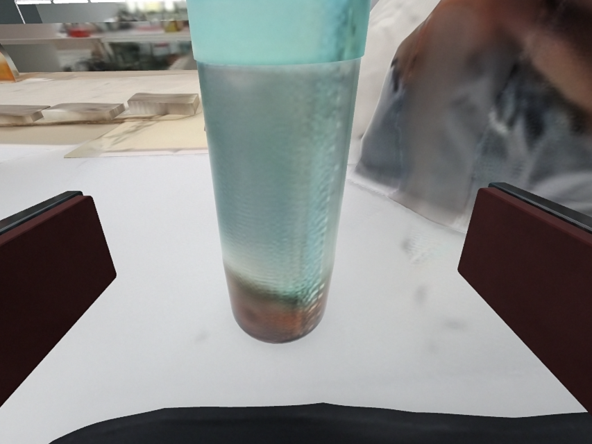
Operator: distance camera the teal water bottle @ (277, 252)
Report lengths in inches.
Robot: About 5.7in.
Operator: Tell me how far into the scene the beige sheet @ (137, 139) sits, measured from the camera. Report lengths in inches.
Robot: About 20.3in.
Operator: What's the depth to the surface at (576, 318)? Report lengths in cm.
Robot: About 4.7cm.
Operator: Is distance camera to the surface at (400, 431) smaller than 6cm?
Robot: No.
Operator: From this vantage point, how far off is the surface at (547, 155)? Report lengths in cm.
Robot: About 21.9cm.
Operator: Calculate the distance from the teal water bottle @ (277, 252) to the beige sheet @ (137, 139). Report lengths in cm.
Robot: About 49.2cm.
